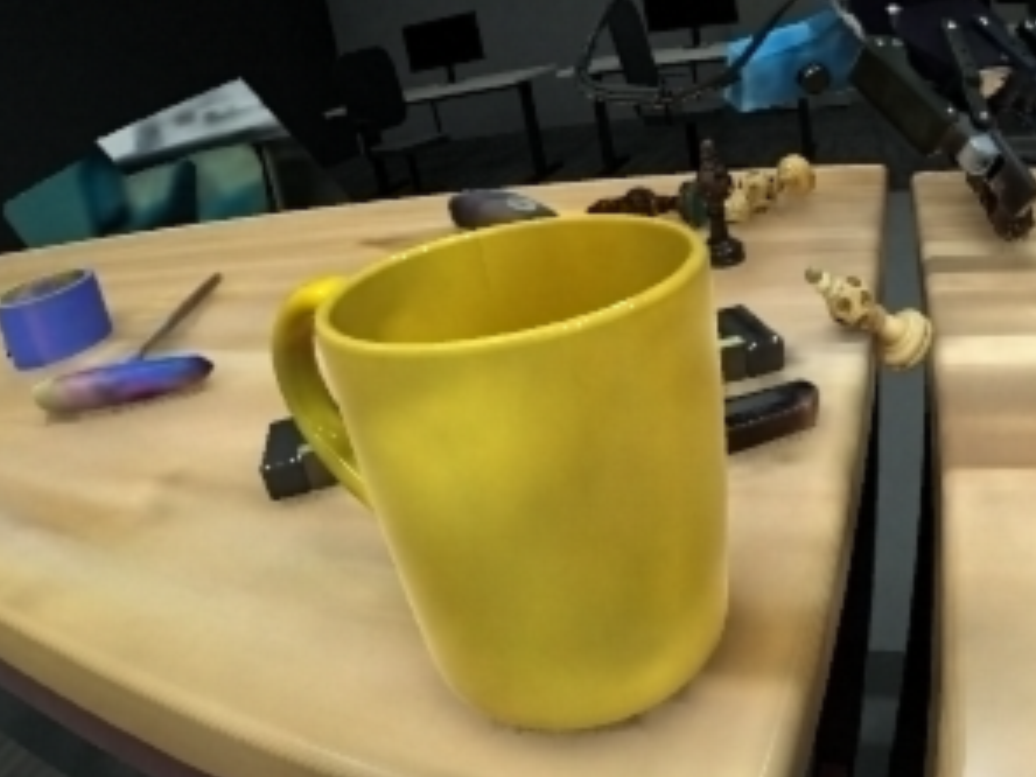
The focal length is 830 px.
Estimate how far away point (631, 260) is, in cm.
20.5
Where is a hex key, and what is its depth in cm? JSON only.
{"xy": [148, 383], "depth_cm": 42.3}
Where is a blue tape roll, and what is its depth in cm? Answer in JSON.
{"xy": [43, 334], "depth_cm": 53.0}
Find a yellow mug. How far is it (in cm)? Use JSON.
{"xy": [484, 467], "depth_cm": 14.7}
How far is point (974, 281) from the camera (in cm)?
37.3
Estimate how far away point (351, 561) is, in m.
0.261
